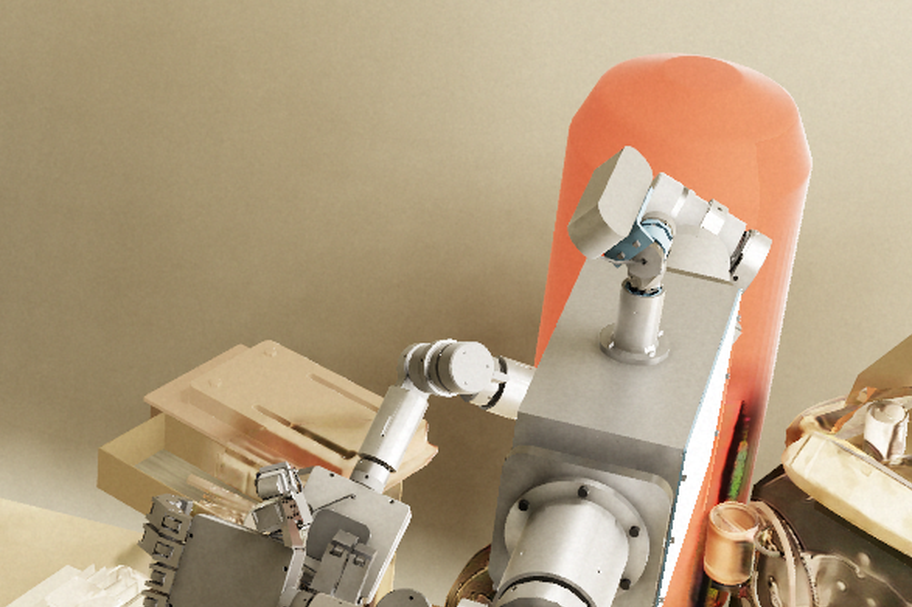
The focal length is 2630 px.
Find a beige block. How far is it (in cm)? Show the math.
Position in the image: (901, 514)
Opposite edges: (849, 521), (885, 466)
Span in the image = √((885 − 849)² + (521 − 466)²) = 66 px
Real span ≈ 9.8 cm
Distance from the camera = focal length × real span / span in the image = 2630 × 9.8 / 66 = 390.5 cm
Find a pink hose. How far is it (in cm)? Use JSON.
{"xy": [786, 548], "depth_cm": 403.9}
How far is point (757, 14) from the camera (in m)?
4.404
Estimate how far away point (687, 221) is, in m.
2.973
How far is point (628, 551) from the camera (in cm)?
248.2
